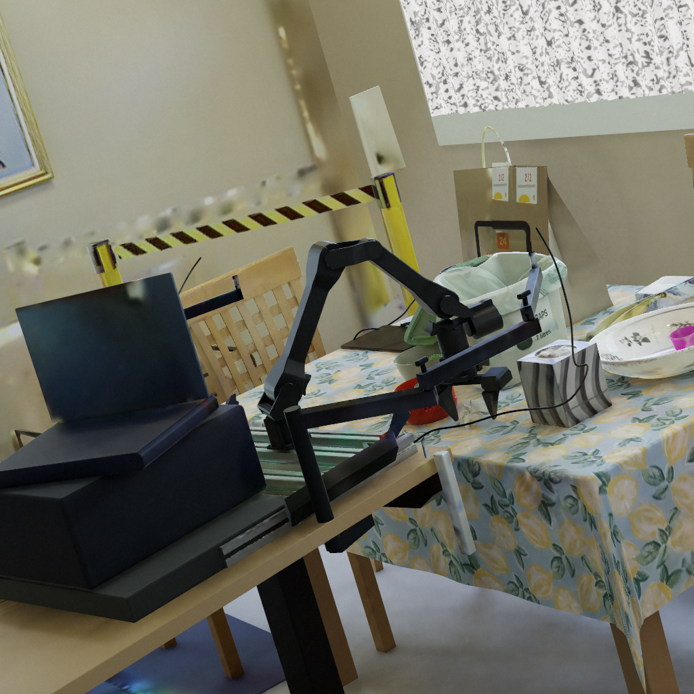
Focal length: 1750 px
range to the point at column 80, row 385 (meters): 3.1
depth reading for the point at column 150, row 547 (meters): 2.9
the laptop at column 117, row 354 depth value (meters): 3.1
the point at column 153, row 621 camera depth (meters): 2.8
foreground pick, the point at column 199, row 232 vs the point at column 411, row 515: point at column 411, row 515
